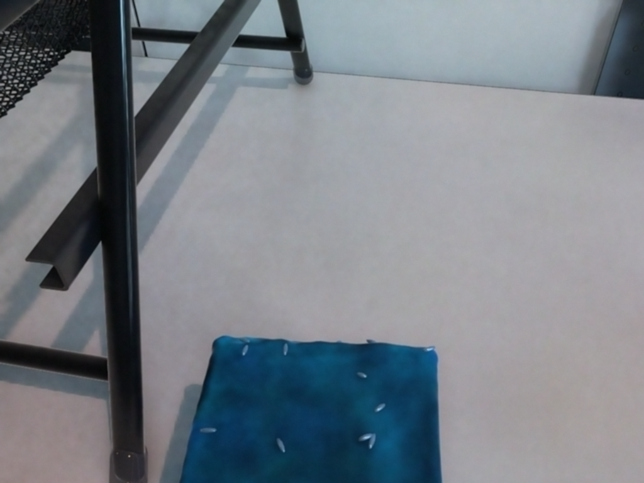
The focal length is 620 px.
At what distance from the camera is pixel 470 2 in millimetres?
356

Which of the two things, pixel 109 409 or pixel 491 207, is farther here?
pixel 491 207

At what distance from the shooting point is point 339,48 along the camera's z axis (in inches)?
15.50

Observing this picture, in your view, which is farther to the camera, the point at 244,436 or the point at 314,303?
the point at 314,303

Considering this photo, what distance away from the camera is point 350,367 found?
15.6 centimetres

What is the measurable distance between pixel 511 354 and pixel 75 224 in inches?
6.19

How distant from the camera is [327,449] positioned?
0.141 meters

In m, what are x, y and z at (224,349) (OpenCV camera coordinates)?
(-0.025, 0.028, 0.162)

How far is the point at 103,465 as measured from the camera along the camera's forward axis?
204 mm

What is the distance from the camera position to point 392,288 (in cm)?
25.4

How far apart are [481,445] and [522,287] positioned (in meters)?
0.074

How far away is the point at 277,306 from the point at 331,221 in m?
0.054

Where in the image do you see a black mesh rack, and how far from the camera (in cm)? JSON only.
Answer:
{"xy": [77, 239], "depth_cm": 15.8}

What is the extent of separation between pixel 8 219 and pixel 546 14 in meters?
0.303

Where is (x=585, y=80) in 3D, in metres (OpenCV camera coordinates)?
(0.157, -0.097, 0.373)

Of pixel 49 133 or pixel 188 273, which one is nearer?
pixel 188 273

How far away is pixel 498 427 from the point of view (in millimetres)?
209

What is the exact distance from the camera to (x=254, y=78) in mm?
378
